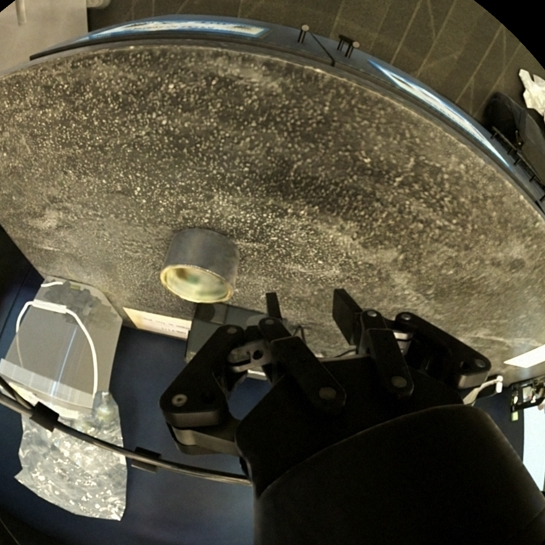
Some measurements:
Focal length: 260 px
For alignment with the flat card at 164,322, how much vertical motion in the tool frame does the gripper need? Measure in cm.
down 20.4
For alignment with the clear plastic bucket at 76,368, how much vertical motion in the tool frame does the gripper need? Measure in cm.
down 19.3
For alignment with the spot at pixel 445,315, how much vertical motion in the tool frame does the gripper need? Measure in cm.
down 9.1
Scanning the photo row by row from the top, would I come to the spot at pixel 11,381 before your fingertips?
no
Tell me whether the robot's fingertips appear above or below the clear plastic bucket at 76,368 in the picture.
above
